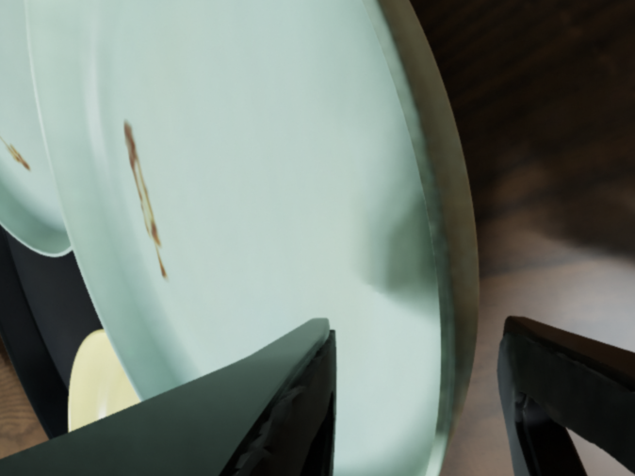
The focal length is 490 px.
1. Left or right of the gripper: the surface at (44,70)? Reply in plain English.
I'm going with left.
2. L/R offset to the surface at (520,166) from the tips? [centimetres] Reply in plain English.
2.6 cm right, roughly.
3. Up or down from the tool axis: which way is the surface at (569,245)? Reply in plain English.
Move the gripper up.
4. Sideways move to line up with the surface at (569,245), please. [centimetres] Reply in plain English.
Just about 3.6 cm right.
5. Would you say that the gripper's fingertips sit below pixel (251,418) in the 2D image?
No.
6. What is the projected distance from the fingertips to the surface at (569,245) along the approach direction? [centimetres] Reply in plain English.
2.5 cm or so.
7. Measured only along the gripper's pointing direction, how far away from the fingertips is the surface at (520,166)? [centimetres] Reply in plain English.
3.4 cm in the pointing direction.
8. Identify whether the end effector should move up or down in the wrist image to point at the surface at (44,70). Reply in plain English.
Head up to aim at the surface at (44,70).
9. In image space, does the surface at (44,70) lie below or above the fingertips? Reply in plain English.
In the photo, the surface at (44,70) is above the fingertips.
